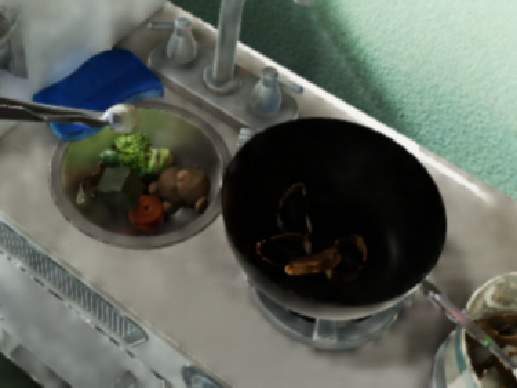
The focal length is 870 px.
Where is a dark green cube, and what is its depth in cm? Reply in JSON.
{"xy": [123, 182], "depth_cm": 79.7}
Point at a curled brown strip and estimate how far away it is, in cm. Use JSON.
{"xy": [335, 275], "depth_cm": 67.4}
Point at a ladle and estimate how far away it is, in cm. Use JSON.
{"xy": [457, 316], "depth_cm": 59.7}
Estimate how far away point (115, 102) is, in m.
0.818
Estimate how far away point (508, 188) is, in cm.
105.9
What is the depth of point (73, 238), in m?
0.732
